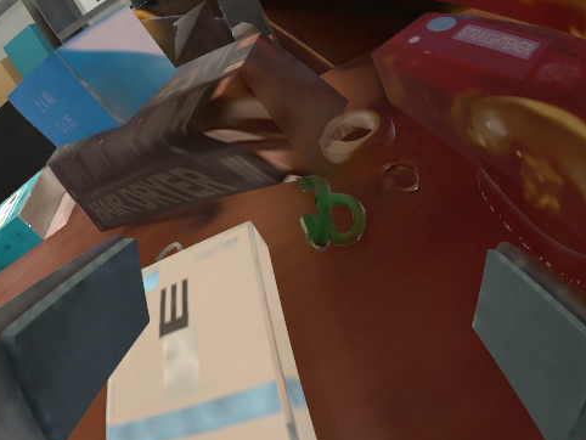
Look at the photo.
| distant one of the hair dryer box located at (259, 123), the open teal box located at (1, 238) | the open teal box |
| range to pixel (226, 28) | 30.6 cm |
| straight-line distance pixel (137, 265) to the hair dryer box located at (259, 123) | 15.1 cm |
| pixel (529, 1) depth (from camera) | 8.2 cm |
| range the tape roll located at (370, 142) to the open teal box located at (1, 238) | 42.5 cm |
| more remote of the tape roll located at (370, 142) and pixel (494, 355) | the tape roll located at (370, 142) |
| depth of pixel (120, 150) | 23.3 cm |
